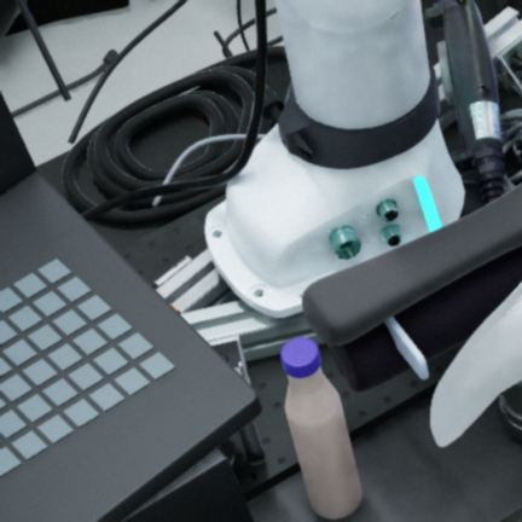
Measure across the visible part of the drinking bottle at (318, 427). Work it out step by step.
Actual span: about 4.1 cm
Edge pixels: (291, 434), (345, 421)
Apparent span = sqrt((345 - 291)^2 + (434 - 421)^2) = 56 px
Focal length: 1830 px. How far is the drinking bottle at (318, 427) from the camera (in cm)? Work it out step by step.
Distance = focal length * actual span / apparent span = 1830 * 4.1 / 56 = 134.0 cm
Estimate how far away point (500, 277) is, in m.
1.417
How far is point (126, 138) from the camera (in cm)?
172.5
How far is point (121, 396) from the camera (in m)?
1.380
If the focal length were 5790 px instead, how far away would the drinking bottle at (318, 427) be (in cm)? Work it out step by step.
Distance = focal length * actual span / apparent span = 5790 * 4.1 / 56 = 423.9 cm
